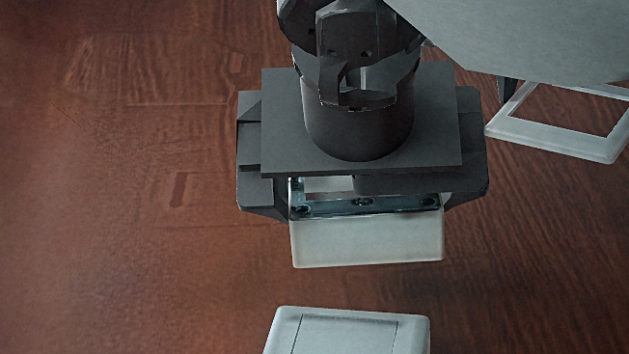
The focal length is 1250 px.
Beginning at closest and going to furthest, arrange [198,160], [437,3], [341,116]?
[437,3], [341,116], [198,160]

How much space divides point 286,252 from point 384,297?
0.082m

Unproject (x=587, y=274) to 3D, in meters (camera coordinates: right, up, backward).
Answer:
(0.172, -0.061, -0.783)

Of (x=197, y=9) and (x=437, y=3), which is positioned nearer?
(x=437, y=3)

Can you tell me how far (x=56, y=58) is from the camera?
1.085 m

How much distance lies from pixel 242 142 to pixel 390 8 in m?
0.171

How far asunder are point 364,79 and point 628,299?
273 mm

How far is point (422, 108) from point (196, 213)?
26.5 centimetres

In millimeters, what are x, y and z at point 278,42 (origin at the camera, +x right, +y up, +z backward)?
(-31, 117, -1087)

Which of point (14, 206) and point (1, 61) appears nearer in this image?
point (14, 206)

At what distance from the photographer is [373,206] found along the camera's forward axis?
0.691 m

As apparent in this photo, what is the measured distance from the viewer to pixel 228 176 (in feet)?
2.971

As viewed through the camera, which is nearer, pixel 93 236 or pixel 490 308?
pixel 490 308

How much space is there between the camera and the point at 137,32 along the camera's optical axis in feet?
3.676

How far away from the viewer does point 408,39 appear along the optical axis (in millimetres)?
541

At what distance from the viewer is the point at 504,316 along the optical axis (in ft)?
2.468

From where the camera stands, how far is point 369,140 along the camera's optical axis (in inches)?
24.24

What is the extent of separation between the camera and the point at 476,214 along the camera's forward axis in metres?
0.846

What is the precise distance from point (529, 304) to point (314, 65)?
0.837 feet

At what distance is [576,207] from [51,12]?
1.837 feet

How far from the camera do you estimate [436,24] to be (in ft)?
1.605

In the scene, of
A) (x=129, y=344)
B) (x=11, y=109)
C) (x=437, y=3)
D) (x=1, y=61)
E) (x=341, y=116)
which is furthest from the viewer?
(x=1, y=61)

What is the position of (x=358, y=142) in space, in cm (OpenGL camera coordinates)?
(2.2, 1.7, -61.7)
